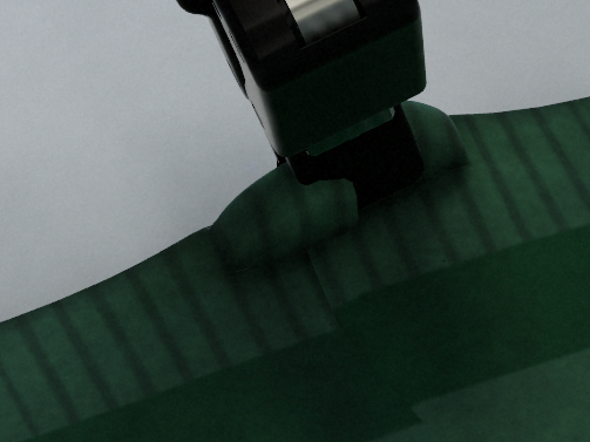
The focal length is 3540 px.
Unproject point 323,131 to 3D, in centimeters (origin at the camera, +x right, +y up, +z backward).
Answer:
(0.5, 1.4, -56.9)

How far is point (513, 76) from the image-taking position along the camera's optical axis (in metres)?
0.722

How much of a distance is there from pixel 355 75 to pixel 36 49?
0.218 metres

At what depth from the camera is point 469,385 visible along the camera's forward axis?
600 millimetres

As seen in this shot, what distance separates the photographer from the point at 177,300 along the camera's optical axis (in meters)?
0.624

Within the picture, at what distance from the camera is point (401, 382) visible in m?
0.602

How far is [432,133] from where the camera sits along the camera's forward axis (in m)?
0.626

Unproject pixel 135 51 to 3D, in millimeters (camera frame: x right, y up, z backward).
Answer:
(-34, 36, -745)

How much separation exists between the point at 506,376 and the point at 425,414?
0.052 ft

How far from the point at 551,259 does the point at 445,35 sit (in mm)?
128

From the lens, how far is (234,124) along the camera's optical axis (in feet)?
2.346

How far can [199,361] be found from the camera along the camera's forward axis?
2.007ft

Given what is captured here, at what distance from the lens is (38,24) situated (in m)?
0.760

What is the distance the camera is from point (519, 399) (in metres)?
0.596

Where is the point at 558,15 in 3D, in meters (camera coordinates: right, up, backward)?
(0.055, 0.043, -0.742)
